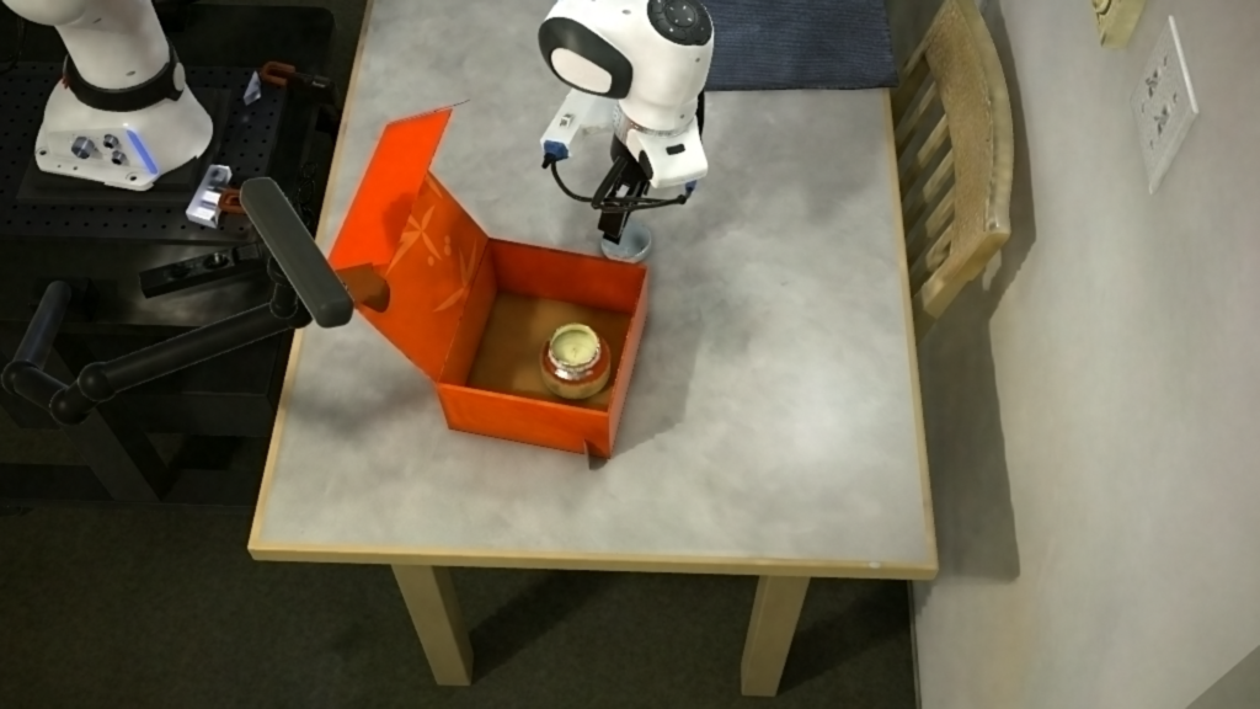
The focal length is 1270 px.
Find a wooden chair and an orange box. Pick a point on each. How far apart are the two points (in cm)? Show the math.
Wooden chair: pixel (982, 197), depth ≈ 151.3 cm
Orange box: pixel (439, 305), depth ≈ 141.0 cm
Offset across the image ≈ 64.6 cm
Depth offset = 151.3 - 141.0 = 10.3 cm
Distance = √(offset across the image² + depth offset²) = √(64.6² + 10.3²) = 65.4 cm
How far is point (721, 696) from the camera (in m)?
2.070
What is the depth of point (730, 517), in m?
1.414
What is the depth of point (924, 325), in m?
1.624
